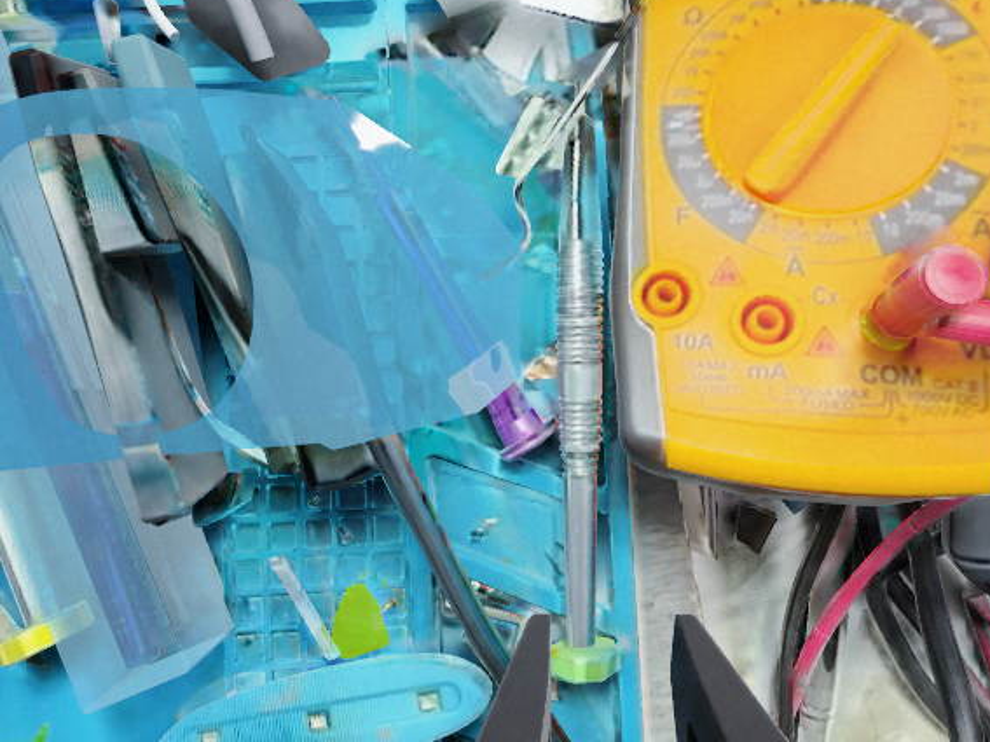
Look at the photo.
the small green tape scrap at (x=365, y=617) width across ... 1.2 cm
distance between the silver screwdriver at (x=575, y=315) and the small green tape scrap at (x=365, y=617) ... 8.3 cm
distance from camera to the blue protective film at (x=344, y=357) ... 13.7 cm
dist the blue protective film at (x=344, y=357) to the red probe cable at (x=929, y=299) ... 10.0 cm
